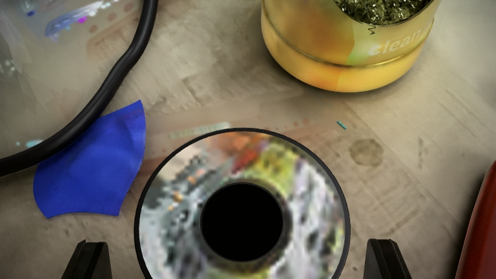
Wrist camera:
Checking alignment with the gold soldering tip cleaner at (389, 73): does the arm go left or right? right
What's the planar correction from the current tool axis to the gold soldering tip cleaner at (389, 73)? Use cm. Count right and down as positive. [5.6, -2.9]
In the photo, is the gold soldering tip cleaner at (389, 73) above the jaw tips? Yes.
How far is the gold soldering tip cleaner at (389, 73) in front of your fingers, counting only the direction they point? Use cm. 6.8
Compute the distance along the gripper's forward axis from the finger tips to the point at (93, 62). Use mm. 85
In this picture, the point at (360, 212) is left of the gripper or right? right
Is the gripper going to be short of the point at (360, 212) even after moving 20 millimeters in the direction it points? Yes.
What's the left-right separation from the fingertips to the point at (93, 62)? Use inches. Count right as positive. -2.3
